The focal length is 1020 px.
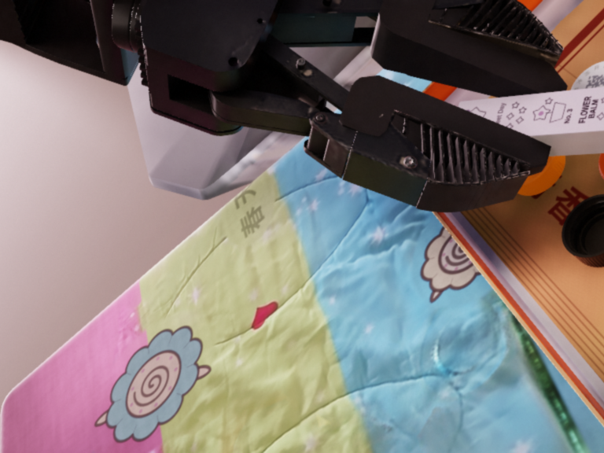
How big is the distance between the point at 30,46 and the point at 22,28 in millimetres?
11

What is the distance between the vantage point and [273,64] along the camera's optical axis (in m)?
0.420

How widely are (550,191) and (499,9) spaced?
0.090 metres

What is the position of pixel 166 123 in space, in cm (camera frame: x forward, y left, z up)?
(104.3, 13.9, 10.5)

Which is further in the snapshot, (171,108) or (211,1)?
(171,108)

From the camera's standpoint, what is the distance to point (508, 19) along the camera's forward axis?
435 millimetres

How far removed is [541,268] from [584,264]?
0.072 ft

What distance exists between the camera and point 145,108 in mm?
1095

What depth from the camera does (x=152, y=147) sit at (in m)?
1.043

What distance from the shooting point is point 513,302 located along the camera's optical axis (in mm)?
427

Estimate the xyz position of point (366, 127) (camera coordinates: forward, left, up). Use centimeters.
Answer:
(40.4, -2.6, 4.0)

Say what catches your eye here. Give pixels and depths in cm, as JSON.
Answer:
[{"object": "white box", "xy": [570, 123], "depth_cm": 40.8}, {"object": "black bottle cap", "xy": [594, 224], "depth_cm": 44.8}]

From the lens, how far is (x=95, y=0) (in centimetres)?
41.6

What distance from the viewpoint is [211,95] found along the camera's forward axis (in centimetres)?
41.8

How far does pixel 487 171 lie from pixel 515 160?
13 millimetres

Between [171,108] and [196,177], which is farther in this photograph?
[196,177]

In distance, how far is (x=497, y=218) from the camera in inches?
19.31

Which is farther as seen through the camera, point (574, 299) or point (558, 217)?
point (558, 217)
